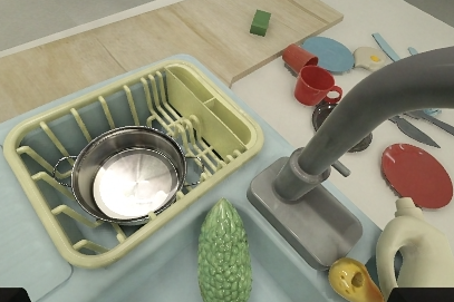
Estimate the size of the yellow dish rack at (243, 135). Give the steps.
Physical size ~ 18.2 cm
Opposite edges: (35, 211), (230, 98)
Size in the image = sqrt((230 - 35)**2 + (211 - 98)**2) = 225 px
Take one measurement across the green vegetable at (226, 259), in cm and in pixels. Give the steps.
Physical size ~ 4.0 cm
Opposite edges: (198, 259), (250, 259)
Size in the image = 250 - 198 = 52 px
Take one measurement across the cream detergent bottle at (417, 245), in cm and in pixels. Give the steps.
Physical size ~ 4.9 cm
Opposite edges: (376, 253), (447, 240)
Size in the image = sqrt((447 - 376)**2 + (253 - 240)**2) = 72 px
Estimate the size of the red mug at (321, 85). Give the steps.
Physical size ~ 6.7 cm
Opposite edges: (294, 85), (337, 85)
Size in the image = 337 - 294 = 43 px
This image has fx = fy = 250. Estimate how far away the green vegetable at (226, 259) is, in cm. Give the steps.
Depth = focal length * physical size / size in the image = 250 * 4.0 / 52 = 19.2 cm
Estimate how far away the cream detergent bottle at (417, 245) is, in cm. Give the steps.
Depth = focal length * physical size / size in the image = 250 * 4.9 / 72 = 17.0 cm
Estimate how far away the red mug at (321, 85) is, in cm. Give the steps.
Depth = focal length * physical size / size in the image = 250 * 6.7 / 43 = 39.0 cm
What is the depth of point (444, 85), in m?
0.068
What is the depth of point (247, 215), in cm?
20.5
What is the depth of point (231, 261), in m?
0.183
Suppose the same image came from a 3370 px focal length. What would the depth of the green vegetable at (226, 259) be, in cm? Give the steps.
Depth = focal length * physical size / size in the image = 3370 * 4.0 / 52 = 259.2 cm
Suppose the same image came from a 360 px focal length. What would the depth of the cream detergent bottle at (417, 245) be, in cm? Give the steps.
Depth = focal length * physical size / size in the image = 360 * 4.9 / 72 = 24.5 cm
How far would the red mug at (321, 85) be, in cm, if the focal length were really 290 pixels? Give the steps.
Depth = focal length * physical size / size in the image = 290 * 6.7 / 43 = 45.2 cm
